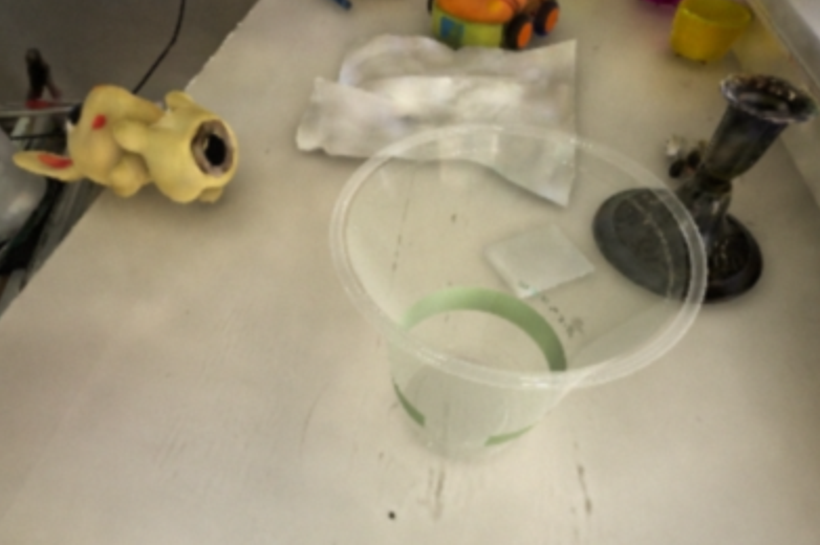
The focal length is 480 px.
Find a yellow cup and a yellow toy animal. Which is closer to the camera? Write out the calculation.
Yellow cup: pixel (714, 30), depth ≈ 38.7 cm
Yellow toy animal: pixel (185, 139), depth ≈ 24.2 cm
Comparison: 24.2 < 38.7
Closer: yellow toy animal
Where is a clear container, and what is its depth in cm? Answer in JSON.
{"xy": [523, 271], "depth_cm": 18.3}
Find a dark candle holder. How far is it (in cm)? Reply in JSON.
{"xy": [732, 139], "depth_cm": 21.9}
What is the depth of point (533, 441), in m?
0.20
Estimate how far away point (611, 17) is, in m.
0.47
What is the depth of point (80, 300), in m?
0.24
